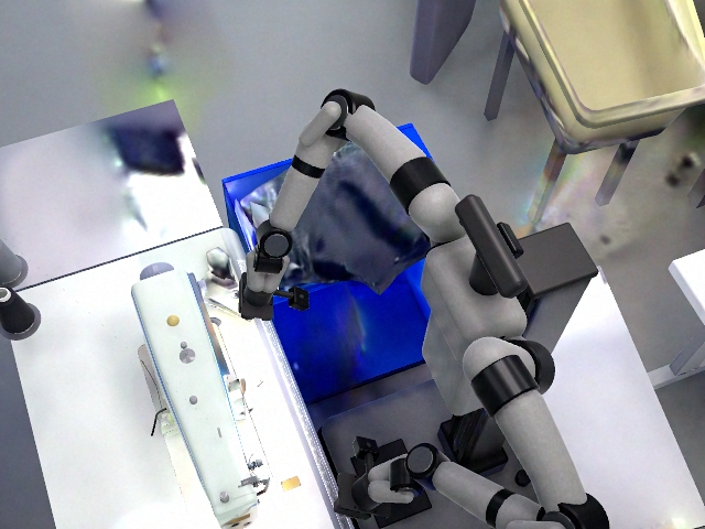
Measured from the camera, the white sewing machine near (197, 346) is 6 ft away.
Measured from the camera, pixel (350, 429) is 8 ft away.
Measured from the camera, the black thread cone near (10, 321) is 6 ft away.
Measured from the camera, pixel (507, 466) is 8 ft away.
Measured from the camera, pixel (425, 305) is 9 ft away.
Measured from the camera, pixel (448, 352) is 6 ft away.
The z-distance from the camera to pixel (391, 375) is 9 ft.
